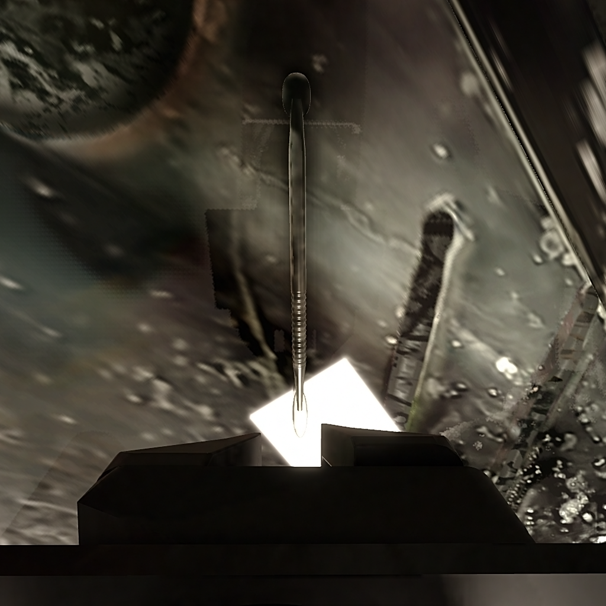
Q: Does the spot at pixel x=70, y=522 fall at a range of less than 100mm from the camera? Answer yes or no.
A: No.
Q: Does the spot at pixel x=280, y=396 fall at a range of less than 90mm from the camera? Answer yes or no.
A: No.
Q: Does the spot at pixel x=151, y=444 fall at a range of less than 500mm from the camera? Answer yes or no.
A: Yes.
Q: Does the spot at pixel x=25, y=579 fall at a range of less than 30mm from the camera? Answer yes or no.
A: No.
